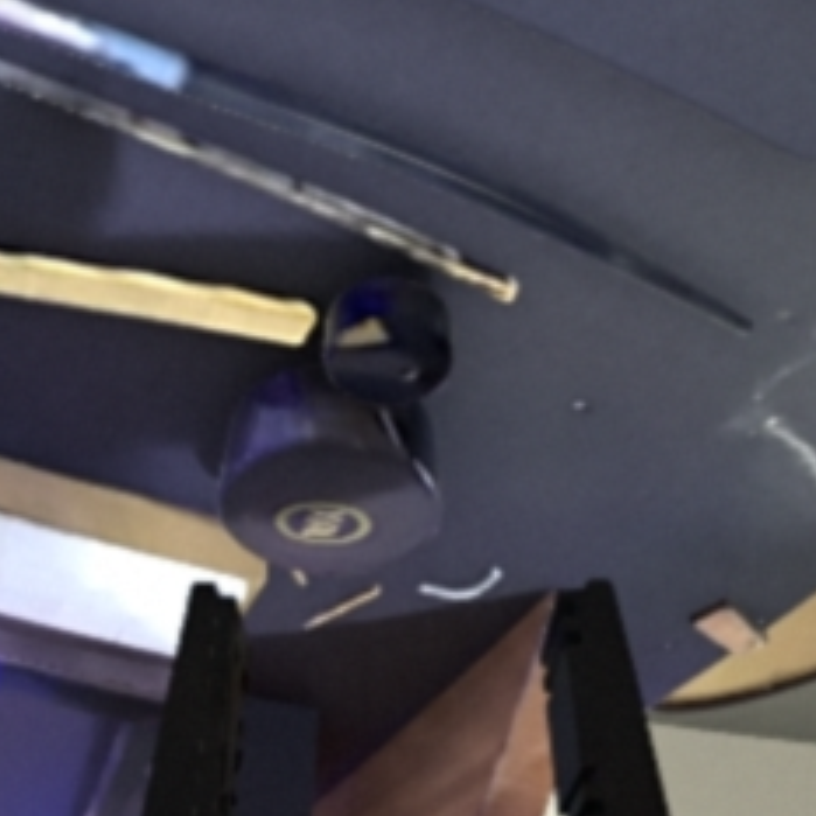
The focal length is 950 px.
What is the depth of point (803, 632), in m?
1.191
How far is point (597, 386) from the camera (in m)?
0.226
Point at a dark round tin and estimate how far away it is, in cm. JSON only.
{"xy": [379, 492], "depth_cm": 21.1}
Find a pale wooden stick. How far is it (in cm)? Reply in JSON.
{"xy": [222, 302], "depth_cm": 19.9}
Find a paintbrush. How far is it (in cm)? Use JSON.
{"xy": [190, 75], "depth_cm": 15.7}
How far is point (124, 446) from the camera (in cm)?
24.7
